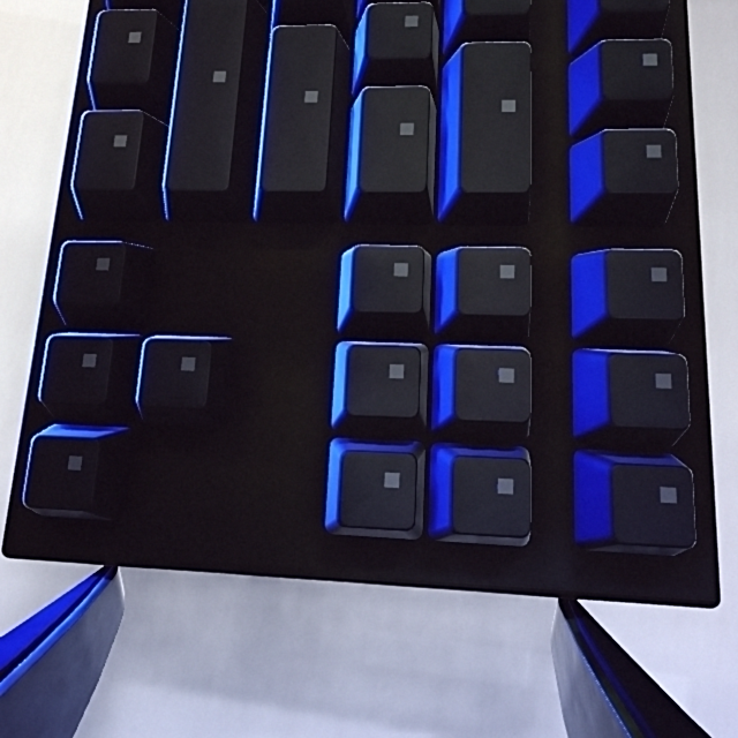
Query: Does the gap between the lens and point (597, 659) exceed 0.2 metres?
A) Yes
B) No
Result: B
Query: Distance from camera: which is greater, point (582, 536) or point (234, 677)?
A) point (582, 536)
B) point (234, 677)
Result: B
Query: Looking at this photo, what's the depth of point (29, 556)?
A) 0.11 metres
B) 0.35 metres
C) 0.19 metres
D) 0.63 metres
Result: A
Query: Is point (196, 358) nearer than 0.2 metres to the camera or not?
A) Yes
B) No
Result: A
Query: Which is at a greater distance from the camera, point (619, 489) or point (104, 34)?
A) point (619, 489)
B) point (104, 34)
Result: B
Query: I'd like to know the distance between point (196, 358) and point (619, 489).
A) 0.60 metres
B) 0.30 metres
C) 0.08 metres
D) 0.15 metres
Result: C
